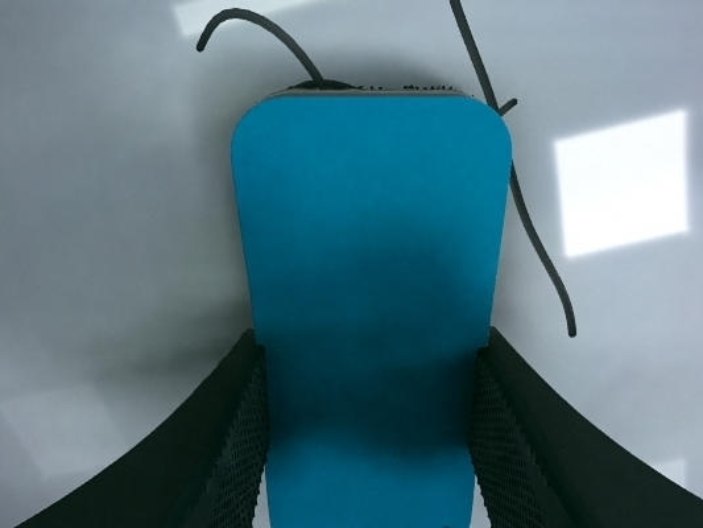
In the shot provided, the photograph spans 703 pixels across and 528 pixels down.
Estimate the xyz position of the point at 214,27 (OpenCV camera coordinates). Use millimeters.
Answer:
(-27, -47, 103)

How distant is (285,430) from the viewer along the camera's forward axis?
114mm

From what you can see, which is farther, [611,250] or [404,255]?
[611,250]

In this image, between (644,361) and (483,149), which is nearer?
(483,149)

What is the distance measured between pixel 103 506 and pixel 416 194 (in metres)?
0.07

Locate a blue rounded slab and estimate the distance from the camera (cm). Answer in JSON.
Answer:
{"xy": [342, 306], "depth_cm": 10.1}

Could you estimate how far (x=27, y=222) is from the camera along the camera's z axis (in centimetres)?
12.1

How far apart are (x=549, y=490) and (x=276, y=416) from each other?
0.201ft

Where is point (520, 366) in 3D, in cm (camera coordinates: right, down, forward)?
(3.2, 1.9, 9.6)

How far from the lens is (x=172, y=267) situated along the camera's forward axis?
12.5 centimetres

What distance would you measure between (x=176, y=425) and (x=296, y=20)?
7.8cm

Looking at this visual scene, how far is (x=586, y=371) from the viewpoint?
5.29 inches

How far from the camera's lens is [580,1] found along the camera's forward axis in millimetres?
100

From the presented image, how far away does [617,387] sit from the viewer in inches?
5.36

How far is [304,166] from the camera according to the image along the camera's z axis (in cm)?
9.0

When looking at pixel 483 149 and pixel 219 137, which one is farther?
pixel 219 137

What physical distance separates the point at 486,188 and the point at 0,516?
0.17m

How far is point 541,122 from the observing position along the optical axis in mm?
109
